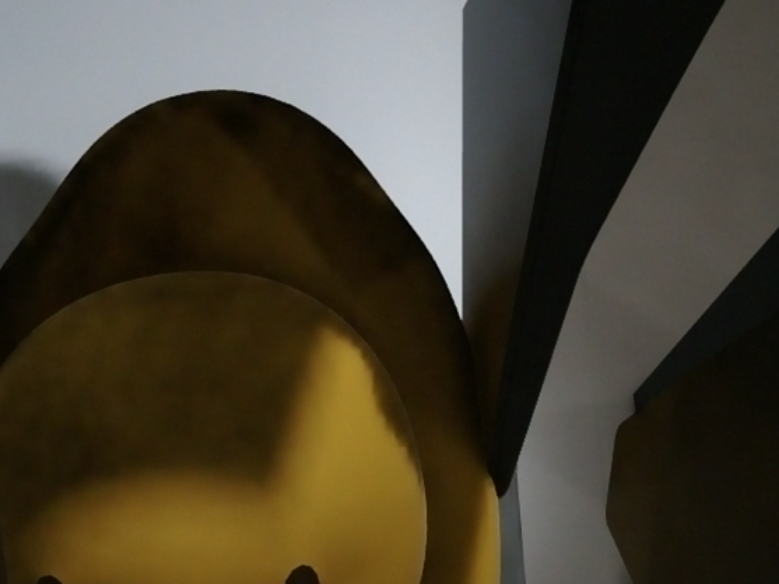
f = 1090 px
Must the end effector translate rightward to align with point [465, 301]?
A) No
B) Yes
B) Yes
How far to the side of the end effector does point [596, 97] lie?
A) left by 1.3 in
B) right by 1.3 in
B) right by 1.3 in
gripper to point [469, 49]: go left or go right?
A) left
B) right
B) right
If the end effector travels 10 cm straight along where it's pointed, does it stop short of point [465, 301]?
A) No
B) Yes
A) No
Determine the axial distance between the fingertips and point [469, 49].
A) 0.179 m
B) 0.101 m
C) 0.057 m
C) 0.057 m
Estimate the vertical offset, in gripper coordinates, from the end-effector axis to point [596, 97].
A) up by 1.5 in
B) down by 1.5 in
A) up by 1.5 in
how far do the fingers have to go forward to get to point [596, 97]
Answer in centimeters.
0.9 cm.
